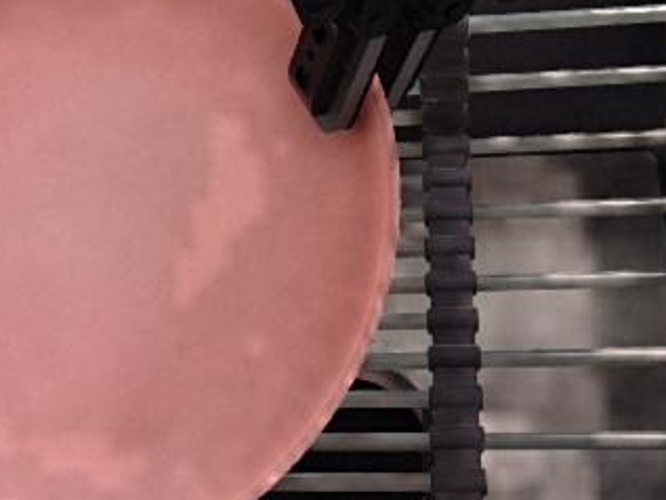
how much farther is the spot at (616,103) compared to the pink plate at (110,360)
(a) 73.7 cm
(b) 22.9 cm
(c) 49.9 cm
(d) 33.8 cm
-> b
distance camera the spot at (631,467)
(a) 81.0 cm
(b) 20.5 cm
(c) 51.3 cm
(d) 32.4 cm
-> c
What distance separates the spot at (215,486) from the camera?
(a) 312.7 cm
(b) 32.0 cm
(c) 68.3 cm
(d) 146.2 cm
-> b
